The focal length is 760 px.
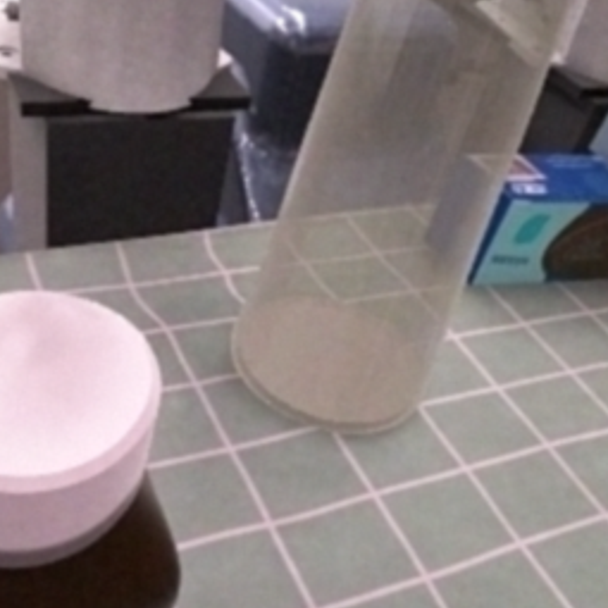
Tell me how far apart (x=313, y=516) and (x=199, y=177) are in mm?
351

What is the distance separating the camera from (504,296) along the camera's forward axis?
463 mm

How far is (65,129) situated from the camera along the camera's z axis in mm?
516

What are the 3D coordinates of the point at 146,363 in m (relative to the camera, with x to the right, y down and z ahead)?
(-0.024, 0.009, 0.111)

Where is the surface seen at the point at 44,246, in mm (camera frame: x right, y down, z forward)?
(-201, -44, 575)

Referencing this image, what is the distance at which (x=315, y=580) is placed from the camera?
0.928ft

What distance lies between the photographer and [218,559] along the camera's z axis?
27.9cm

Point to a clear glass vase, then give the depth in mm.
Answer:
[482, 56], 249 mm

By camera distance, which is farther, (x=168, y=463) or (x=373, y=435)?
(x=373, y=435)

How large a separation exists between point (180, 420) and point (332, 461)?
6.9cm

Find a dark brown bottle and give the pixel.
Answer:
[20,461]

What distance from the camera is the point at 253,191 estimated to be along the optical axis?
728 mm

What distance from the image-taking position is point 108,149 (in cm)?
54.1

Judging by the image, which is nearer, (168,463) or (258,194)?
(168,463)

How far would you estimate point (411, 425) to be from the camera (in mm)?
361

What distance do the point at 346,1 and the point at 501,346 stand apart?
0.430 m

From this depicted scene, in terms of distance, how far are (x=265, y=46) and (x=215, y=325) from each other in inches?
15.36

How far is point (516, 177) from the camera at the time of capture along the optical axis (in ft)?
1.468

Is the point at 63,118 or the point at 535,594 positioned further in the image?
the point at 63,118
